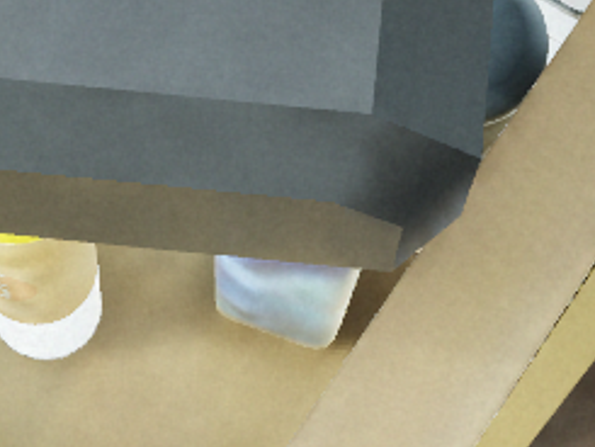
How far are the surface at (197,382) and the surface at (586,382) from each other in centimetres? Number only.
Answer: 55.1
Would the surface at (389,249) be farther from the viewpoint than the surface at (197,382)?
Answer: No.
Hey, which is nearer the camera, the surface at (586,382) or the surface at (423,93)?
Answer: surface at (423,93)
